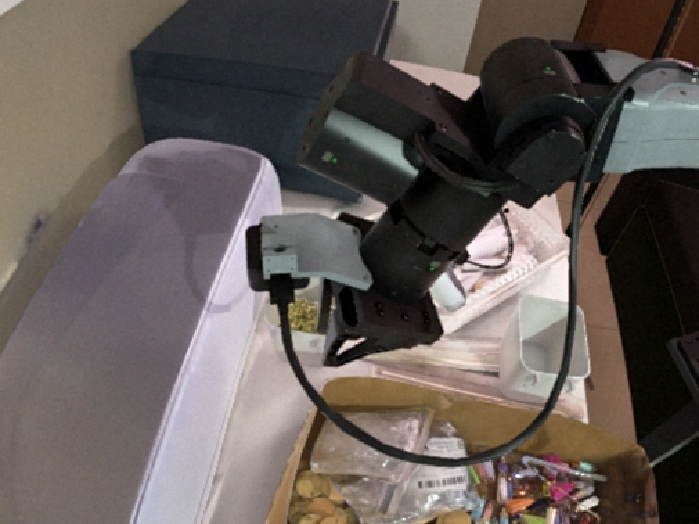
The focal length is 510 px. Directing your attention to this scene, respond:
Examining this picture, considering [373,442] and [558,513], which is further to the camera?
[558,513]

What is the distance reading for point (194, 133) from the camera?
0.666 metres

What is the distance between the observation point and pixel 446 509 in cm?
43.3

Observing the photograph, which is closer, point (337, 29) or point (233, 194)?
point (233, 194)

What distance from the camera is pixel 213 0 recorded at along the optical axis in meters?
0.712

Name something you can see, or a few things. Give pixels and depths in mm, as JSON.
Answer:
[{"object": "white cutting machine", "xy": [78, 420], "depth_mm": 334}]

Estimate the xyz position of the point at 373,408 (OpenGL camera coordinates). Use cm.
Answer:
(2.2, -14.3, -49.1)

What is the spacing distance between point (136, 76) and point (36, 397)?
1.454 feet

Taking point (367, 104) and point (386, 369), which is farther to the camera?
point (386, 369)

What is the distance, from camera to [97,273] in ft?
1.377

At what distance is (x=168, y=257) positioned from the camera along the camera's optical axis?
0.441m

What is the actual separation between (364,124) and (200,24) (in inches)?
20.40

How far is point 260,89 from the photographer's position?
60.5 centimetres

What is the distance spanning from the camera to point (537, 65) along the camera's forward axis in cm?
23.8

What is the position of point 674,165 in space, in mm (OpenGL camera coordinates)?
(190, 54, -256)

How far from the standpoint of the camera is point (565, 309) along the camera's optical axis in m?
0.531

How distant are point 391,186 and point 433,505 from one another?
0.307m

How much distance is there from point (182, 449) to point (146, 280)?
148mm
